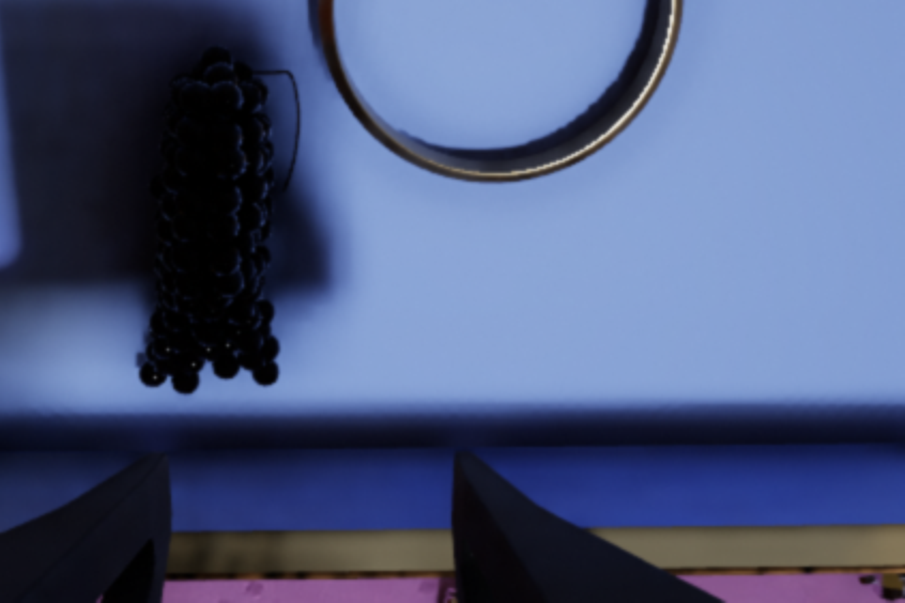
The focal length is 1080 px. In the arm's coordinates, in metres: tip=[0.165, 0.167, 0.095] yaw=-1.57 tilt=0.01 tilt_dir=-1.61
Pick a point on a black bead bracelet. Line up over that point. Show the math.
Black bead bracelet: at (191, 330)
Going straight down, the gripper lands at: (318, 335)
Error right in the picture: about -0.025 m
Error up in the picture: about 0.005 m
Picture right, in the arm's axes = (cos(yaw), sin(yaw)) = (cos(-1.57), sin(-1.57)) = (0.001, -1.000)
Picture up, in the arm's axes = (-sin(yaw), cos(yaw)) = (1.000, 0.001)
Move = error right * picture right + error up * picture up = -0.025 * (0.001, -1.000) + 0.005 * (1.000, 0.001) = (0.005, 0.025) m
New position = tip + move = (0.165, 0.167) + (0.005, 0.025) = (0.170, 0.192) m
Length of the move = sqrt(0.005^2 + 0.025^2) = 0.025 m
Lined up already (within 0.02 m)? 0.025 >= 0.02, so no
